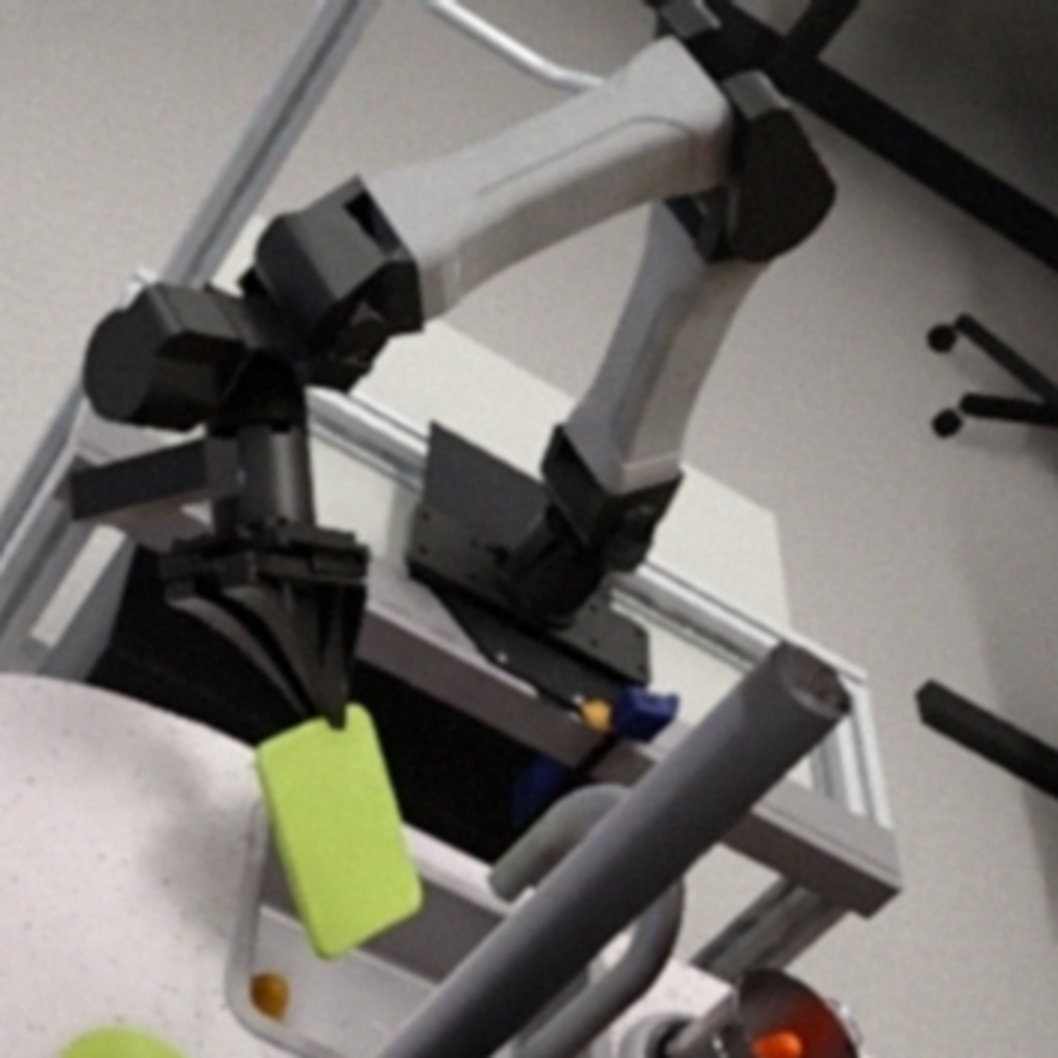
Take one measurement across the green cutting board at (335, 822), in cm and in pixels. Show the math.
Real span ≈ 11.9 cm
Edges: (305, 725), (371, 935)
Span in the image = √((371 − 305)² + (935 − 725)²) = 220 px
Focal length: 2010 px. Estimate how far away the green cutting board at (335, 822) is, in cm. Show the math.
Distance = focal length × real span ÷ span in the image = 2010 × 11.9 ÷ 220 = 108.7 cm
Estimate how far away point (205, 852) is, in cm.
110.6
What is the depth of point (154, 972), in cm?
102.9
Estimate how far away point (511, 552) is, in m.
1.380
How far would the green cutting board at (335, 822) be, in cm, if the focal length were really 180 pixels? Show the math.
Distance = focal length × real span ÷ span in the image = 180 × 11.9 ÷ 220 = 9.7 cm
